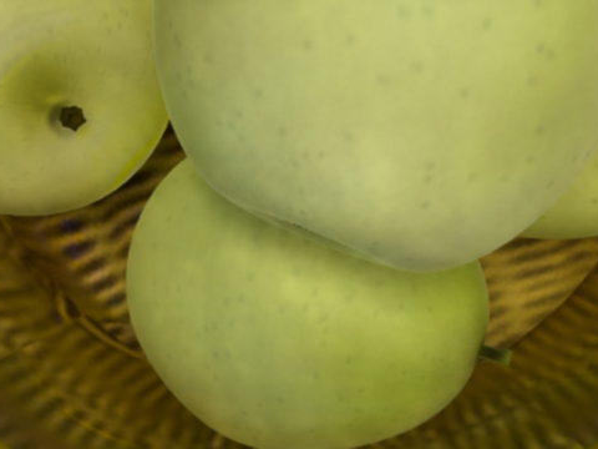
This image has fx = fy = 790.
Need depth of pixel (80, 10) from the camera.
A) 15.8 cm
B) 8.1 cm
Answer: A) 15.8 cm
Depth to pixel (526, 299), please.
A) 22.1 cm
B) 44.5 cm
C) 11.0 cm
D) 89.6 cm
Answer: A) 22.1 cm
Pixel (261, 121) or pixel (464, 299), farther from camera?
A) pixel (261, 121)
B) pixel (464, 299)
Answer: B) pixel (464, 299)
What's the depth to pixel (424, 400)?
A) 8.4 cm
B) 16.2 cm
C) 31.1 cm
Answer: B) 16.2 cm
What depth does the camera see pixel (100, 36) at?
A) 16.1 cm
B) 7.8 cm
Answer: A) 16.1 cm
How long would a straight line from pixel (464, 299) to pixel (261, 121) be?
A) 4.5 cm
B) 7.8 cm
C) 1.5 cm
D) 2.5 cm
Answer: B) 7.8 cm
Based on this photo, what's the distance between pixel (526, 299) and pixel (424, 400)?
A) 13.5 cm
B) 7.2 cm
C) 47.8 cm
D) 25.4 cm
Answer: B) 7.2 cm
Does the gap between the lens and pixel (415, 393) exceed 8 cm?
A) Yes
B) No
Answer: A) Yes
